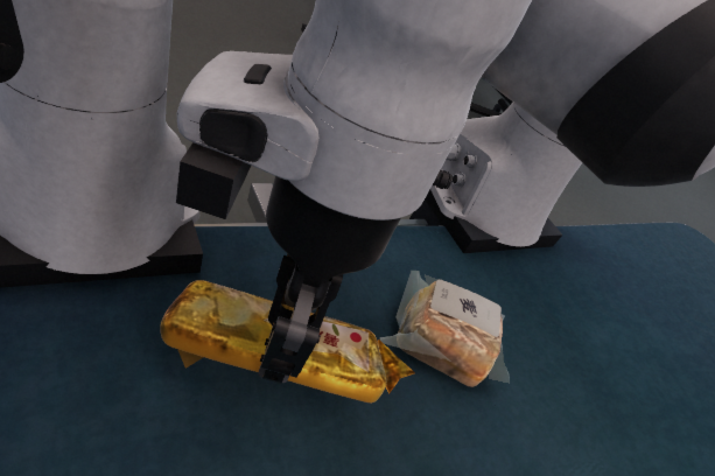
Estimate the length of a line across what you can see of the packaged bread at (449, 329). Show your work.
Actual span ~ 11.3 cm
Edge pixels: (398, 306), (502, 353)
Apparent span = sqrt((502 - 398)**2 + (353 - 306)**2) = 114 px
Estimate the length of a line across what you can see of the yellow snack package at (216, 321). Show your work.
Actual span ~ 5.6 cm
Edge pixels: (206, 358), (227, 287)
Apparent span = sqrt((227 - 206)**2 + (358 - 287)**2) = 74 px
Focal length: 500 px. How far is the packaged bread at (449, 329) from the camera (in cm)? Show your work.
Distance from the camera = focal length * actual span / apparent span = 500 * 11.3 / 114 = 49.6 cm
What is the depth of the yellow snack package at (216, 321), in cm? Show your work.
Distance from the camera = focal length * actual span / apparent span = 500 * 5.6 / 74 = 37.8 cm
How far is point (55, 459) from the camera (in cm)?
33.4
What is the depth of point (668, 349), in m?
0.65
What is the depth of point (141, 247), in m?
0.43
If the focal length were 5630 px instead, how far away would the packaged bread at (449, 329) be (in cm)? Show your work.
Distance from the camera = focal length * actual span / apparent span = 5630 * 11.3 / 114 = 558.1 cm
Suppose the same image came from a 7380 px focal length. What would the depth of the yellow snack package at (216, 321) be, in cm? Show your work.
Distance from the camera = focal length * actual span / apparent span = 7380 * 5.6 / 74 = 558.5 cm
